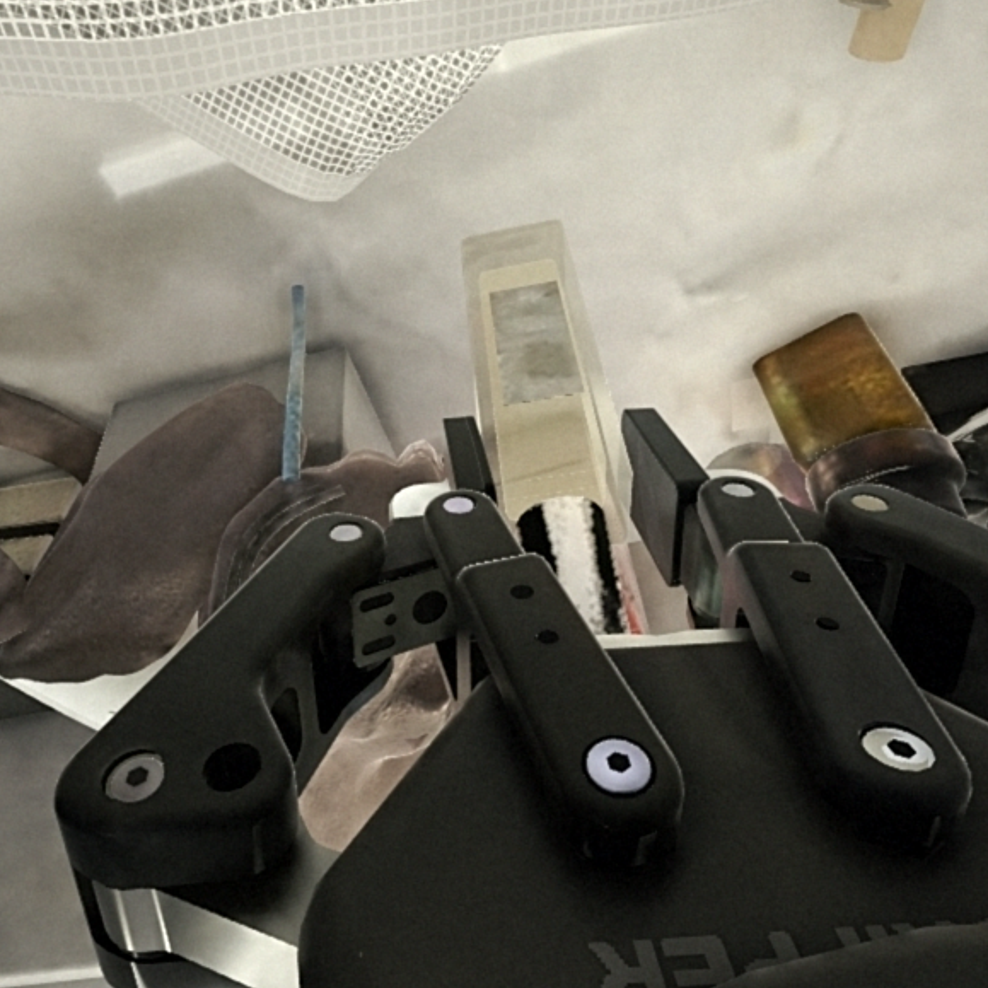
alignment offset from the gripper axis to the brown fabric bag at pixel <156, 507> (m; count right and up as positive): (-0.102, -0.037)
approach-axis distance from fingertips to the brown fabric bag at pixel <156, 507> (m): 0.044
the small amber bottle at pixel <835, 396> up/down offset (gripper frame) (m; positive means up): -0.025
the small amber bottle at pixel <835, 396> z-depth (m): 0.270
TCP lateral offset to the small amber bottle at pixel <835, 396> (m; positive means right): 0.122
